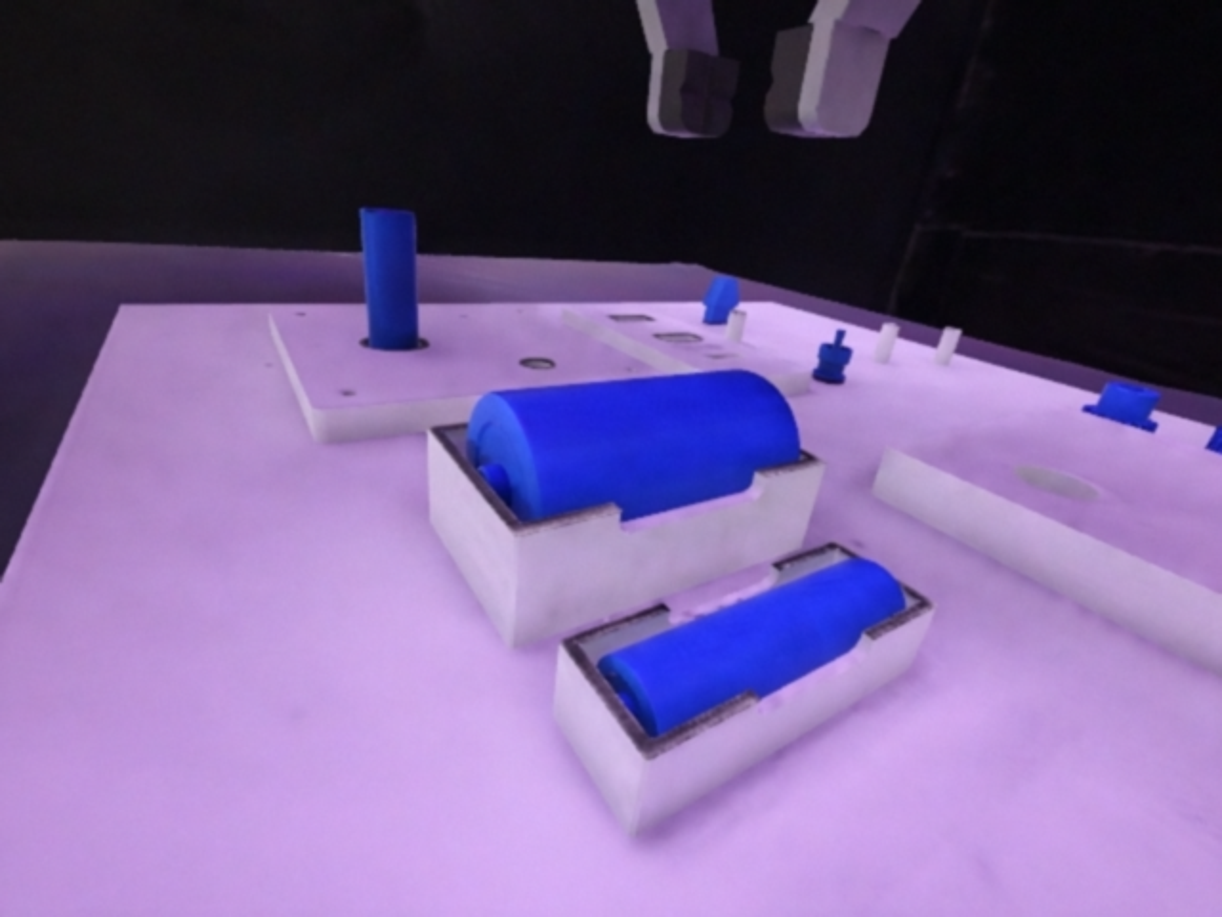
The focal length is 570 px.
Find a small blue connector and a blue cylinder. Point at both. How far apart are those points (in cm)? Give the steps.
Small blue connector: pixel (831, 352), depth ≈ 23.3 cm
Blue cylinder: pixel (382, 235), depth ≈ 17.1 cm
Offset in the image plane ≈ 16.1 cm
Depth offset = 23.3 - 17.1 = 6.2 cm
Total distance = sqrt(offset in the image plane^2 + depth offset^2) = sqrt(16.1^2 + 6.2^2) = 17.3 cm
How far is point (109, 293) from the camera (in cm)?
27.0
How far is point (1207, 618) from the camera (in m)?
0.098
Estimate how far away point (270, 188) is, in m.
0.852
